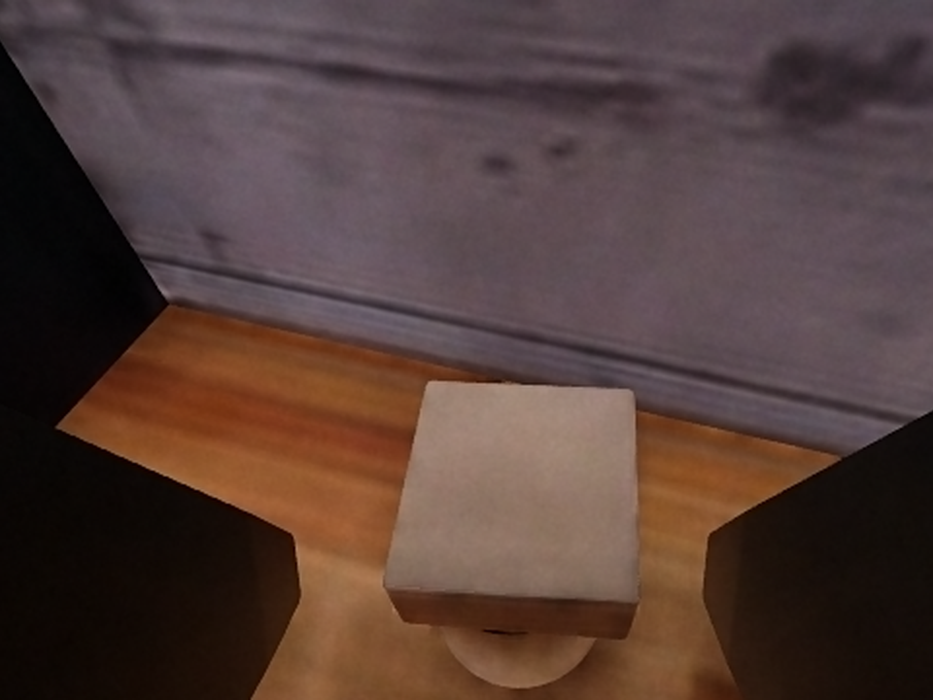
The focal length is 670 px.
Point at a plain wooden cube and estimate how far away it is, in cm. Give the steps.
Position in the image: (539, 498)
Edge pixels: (509, 631), (525, 385)
Span in the image = sqrt((525 - 509)^2 + (631 - 385)^2) = 247 px
Real span: about 3.1 cm
Depth = focal length * real span / span in the image = 670 * 3.1 / 247 = 8.4 cm
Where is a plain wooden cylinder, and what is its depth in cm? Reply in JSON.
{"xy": [514, 658], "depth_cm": 9.2}
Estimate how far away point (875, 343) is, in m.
0.105
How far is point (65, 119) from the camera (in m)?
0.120
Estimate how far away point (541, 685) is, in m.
0.107
